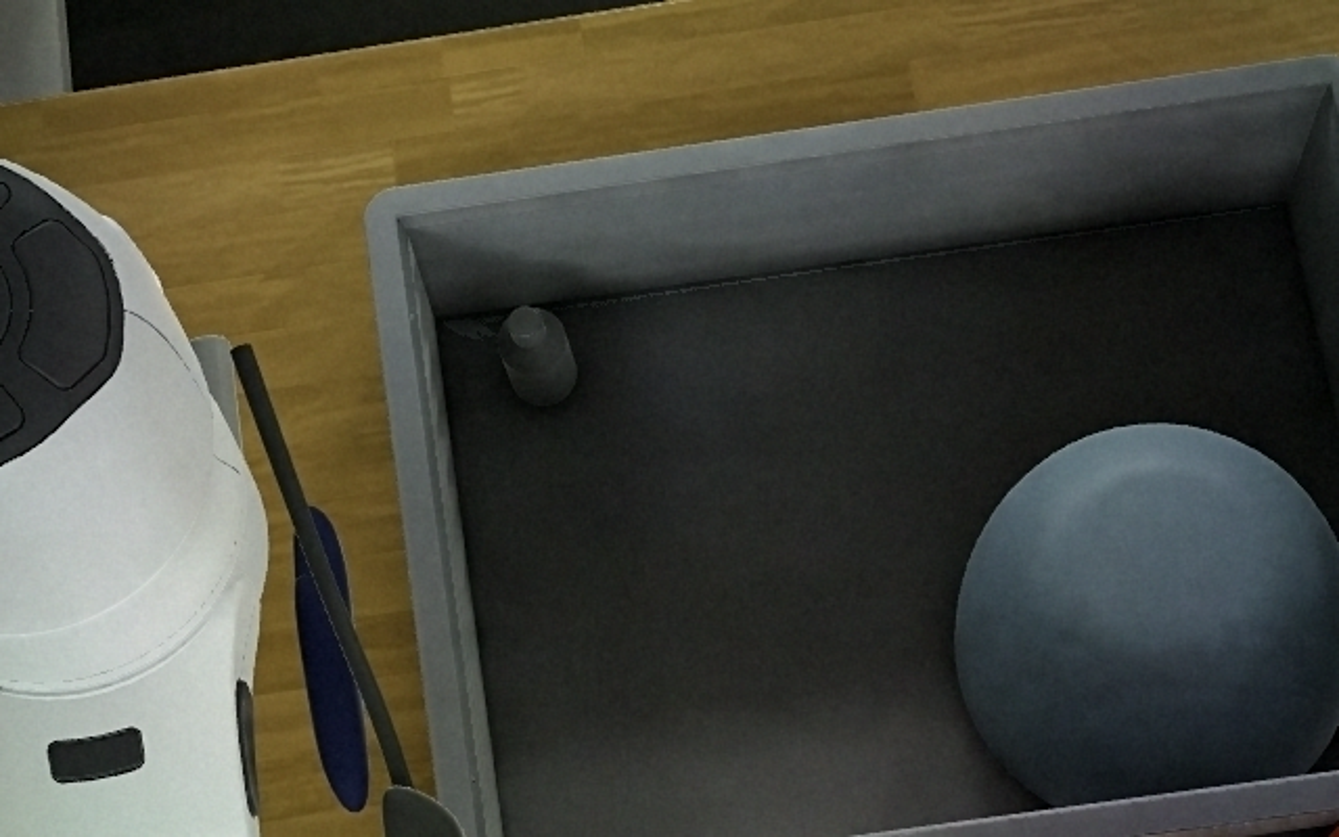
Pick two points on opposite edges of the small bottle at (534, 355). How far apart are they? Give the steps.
Physical size ~ 2.8 cm
Endpoints: (504, 366), (568, 344)
Size in pixels = sqrt((568 - 504)**2 + (366 - 344)**2) = 68 px
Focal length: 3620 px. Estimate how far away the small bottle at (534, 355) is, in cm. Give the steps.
Depth = focal length * physical size / size in pixels = 3620 * 2.8 / 68 = 149.1 cm
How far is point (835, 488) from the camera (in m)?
1.482
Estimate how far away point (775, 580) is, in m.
1.469
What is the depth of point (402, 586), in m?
1.484
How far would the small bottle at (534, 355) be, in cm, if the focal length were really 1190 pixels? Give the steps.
Depth = focal length * physical size / size in pixels = 1190 * 2.8 / 68 = 49.0 cm
